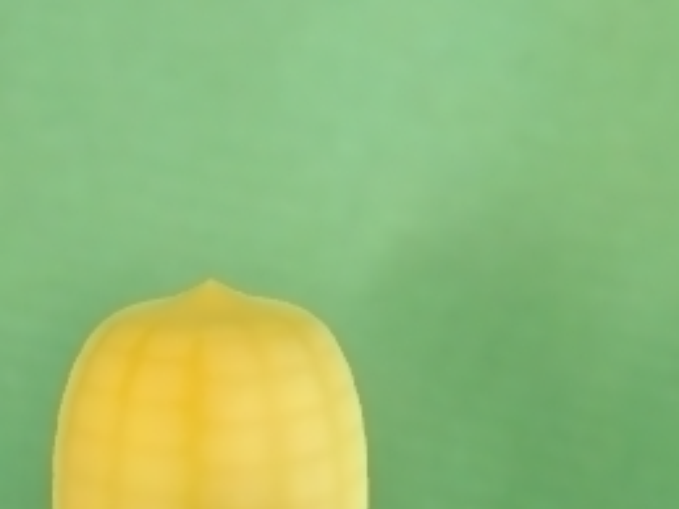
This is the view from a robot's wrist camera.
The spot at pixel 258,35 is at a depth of 14.4 centimetres.
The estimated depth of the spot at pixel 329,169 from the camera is 14.5 centimetres.
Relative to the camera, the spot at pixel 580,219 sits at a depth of 14.5 centimetres.
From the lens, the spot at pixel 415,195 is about 14.5 centimetres away.
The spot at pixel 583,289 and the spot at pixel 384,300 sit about 1.5 centimetres from each other.
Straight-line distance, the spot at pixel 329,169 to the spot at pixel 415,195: 0.7 centimetres.
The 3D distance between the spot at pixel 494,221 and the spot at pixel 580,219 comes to 0.6 centimetres.
